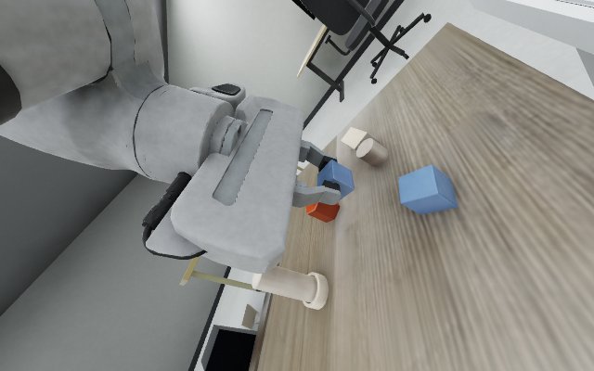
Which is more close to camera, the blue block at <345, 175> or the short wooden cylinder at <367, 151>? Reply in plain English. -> From the camera's viewpoint, the closer of the blue block at <345, 175> and the short wooden cylinder at <367, 151> is the blue block.
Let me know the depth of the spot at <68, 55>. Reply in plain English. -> The range from the camera to the spot at <68, 55> is 84mm.
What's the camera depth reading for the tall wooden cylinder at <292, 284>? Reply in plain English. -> The image puts the tall wooden cylinder at <292, 284> at a depth of 204mm.
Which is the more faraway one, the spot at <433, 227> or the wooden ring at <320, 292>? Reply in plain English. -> From the camera's viewpoint, the farther of the spot at <433, 227> and the wooden ring at <320, 292> is the wooden ring at <320, 292>.
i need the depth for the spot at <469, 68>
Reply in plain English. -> The range from the camera to the spot at <469, 68> is 182mm.
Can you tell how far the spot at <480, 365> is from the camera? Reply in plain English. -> From where the picture was taken, the spot at <480, 365> is about 96mm away.
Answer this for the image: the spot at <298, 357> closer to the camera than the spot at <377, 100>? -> yes
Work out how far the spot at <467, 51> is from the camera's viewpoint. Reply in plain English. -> The depth of the spot at <467, 51> is 193mm.
